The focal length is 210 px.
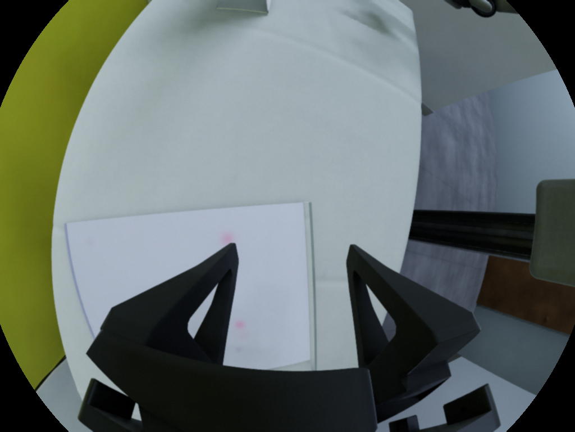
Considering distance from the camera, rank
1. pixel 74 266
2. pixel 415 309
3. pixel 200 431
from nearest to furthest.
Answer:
pixel 200 431, pixel 415 309, pixel 74 266

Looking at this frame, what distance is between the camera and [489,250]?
0.337 m

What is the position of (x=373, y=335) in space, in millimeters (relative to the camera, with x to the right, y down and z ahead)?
(40, 56, 83)

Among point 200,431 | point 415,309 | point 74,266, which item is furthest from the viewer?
point 74,266

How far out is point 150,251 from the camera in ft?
0.612

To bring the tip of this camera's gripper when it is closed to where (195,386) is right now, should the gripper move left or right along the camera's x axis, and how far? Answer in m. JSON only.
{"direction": "left", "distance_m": 0.022}

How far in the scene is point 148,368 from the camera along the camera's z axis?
3.1cm

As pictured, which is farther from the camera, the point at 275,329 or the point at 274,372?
the point at 275,329

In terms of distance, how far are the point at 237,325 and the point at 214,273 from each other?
16.9 cm

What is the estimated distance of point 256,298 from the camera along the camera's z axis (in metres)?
0.219

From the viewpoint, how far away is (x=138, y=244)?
183mm

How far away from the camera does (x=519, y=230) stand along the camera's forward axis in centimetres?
26.3

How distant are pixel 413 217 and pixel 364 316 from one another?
2.149 ft

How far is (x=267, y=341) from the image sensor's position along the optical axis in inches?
8.80

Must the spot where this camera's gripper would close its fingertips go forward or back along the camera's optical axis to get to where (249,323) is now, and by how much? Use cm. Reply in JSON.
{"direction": "forward", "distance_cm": 10.2}

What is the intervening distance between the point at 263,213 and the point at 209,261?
13.5cm

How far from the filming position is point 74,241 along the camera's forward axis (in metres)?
0.157

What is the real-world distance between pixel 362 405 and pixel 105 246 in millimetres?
258

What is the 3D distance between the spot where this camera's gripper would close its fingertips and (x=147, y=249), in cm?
16.5

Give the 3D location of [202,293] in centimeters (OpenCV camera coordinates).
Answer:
(-3.1, 2.8, 6.9)

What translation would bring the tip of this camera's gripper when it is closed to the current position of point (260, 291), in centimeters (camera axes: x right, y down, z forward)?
(-3.3, 6.1, 10.4)

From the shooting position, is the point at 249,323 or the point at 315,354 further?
the point at 249,323

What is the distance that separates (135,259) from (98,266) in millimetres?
56

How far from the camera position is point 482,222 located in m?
0.371

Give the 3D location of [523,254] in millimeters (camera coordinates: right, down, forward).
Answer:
(495, 81, 237)

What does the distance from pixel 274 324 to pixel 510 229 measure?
1.756 feet

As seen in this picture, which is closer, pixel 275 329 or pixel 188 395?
pixel 188 395
